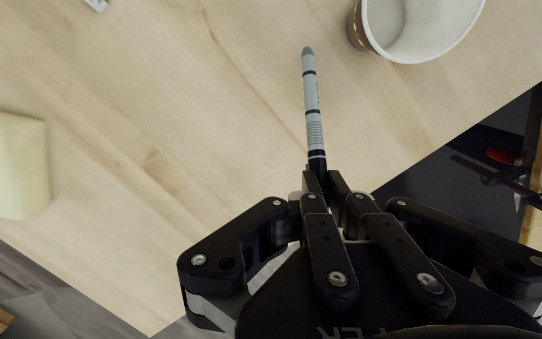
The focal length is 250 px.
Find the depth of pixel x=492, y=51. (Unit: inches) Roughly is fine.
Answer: That's 11 inches.
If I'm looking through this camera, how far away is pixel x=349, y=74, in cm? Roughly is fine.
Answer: Roughly 30 centimetres.
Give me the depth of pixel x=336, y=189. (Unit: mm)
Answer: Estimated at 143 millimetres.
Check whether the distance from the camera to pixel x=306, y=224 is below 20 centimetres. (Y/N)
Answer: Y
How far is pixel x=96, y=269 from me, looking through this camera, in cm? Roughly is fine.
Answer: I'd say 43 centimetres.
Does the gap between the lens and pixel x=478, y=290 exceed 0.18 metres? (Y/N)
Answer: N
